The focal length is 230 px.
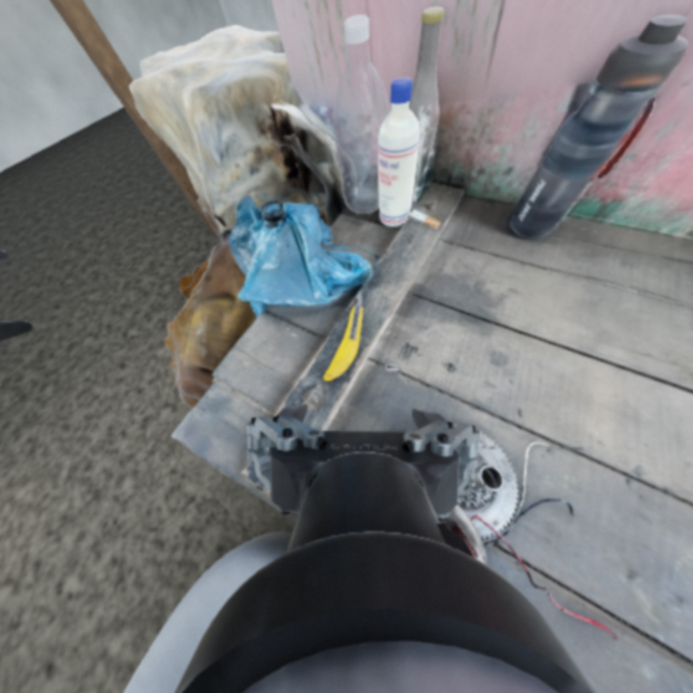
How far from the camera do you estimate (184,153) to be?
0.59m

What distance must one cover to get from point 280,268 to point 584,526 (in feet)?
1.74

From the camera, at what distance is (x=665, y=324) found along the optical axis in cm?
33.5

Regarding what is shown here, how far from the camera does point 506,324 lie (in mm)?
360

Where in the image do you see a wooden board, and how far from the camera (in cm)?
(406, 250), 42.8 cm

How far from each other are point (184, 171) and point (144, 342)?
88.2cm

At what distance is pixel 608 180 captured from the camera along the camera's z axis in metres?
0.39

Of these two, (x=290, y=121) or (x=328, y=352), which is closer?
(x=328, y=352)

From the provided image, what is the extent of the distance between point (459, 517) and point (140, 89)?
0.92 m

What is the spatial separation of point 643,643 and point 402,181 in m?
0.61

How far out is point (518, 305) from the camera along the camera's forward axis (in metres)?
0.37

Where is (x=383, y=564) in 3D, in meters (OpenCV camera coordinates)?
(0.005, 0.032, 0.032)

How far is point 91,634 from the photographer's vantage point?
2.232ft

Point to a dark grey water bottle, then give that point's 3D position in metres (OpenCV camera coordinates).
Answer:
[549, 187], at (0.308, -0.238, 0.357)

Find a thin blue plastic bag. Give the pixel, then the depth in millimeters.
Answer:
(261, 246), 433 millimeters

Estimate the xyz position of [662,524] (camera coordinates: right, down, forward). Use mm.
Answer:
(339, 192, 234)

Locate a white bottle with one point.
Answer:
[395, 158]

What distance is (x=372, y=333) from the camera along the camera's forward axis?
1.167ft

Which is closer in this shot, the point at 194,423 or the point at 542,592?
the point at 542,592

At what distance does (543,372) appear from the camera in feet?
1.05

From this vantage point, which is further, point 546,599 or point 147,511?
point 147,511

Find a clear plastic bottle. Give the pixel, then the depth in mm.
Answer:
[349, 114], 367 mm
